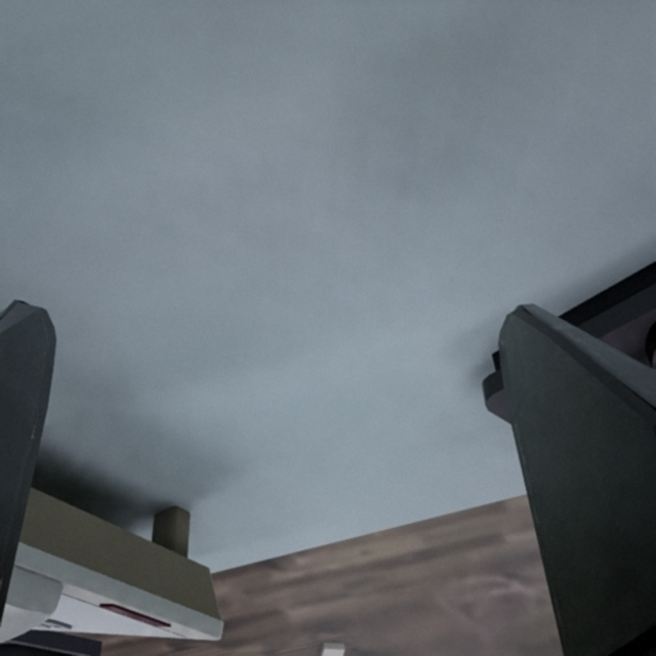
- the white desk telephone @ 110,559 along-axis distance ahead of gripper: 1 in
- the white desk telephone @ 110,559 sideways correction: left: 4 in
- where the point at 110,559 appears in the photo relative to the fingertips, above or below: below
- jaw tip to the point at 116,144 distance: 5 in
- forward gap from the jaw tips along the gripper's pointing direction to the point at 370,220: 4 in
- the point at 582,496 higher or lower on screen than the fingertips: lower
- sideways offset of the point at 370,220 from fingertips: right: 1 in
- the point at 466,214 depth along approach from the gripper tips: 4 in
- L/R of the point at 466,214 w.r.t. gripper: right
